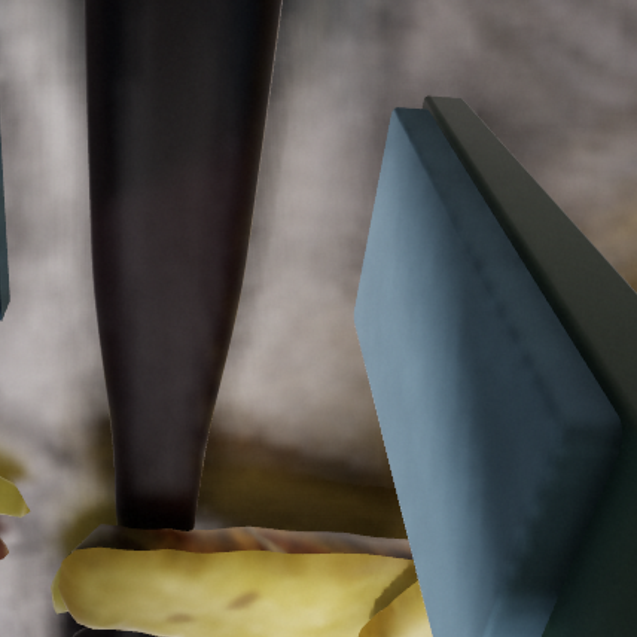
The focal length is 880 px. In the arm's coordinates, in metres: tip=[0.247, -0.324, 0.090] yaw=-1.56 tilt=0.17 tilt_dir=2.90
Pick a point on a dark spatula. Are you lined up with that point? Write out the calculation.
Dark spatula: pixel (180, 18)
Where the gripper would land: (192, 146)
Offset right in the picture ≈ -0.002 m
Offset up in the picture ≈ 0.013 m
Picture right, in the arm's axes = (cos(yaw), sin(yaw)) = (cos(-1.56), sin(-1.56)) = (0.011, -1.000)
Picture up, in the arm's axes = (-sin(yaw), cos(yaw)) = (1.000, 0.011)
Move = offset right × picture right + offset up × picture up = -0.002 × (0.011, -1.000) + 0.013 × (1.000, 0.011) = (0.013, 0.002) m
Goal = tip + move = (0.247, -0.324) + (0.013, 0.002) = (0.260, -0.322) m
Distance to move = √(0.013² + 0.002²) = 0.013 m
Lined up (within 0.02 m)? 0.013 < 0.02, so yes
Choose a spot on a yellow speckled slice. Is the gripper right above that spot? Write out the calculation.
Yellow speckled slice: pixel (298, 582)
Where the gripper would land: (192, 146)
Offset right in the picture ≈ 0.022 m
Offset up in the picture ≈ -0.074 m
Picture right, in the arm's axes = (cos(yaw), sin(yaw)) = (cos(-1.56), sin(-1.56)) = (0.011, -1.000)
Picture up, in the arm's axes = (-sin(yaw), cos(yaw)) = (1.000, 0.011)
Move = offset right × picture right + offset up × picture up = 0.022 × (0.011, -1.000) + (-0.074) × (1.000, 0.011) = (-0.074, -0.023) m
Goal = tip + move = (0.247, -0.324) + (-0.074, -0.023) = (0.173, -0.347) m
Distance to move = √((-0.074)² + (-0.023)²) = 0.077 m
Lined up (within 0.02 m)? 0.077 ≥ 0.02, so no
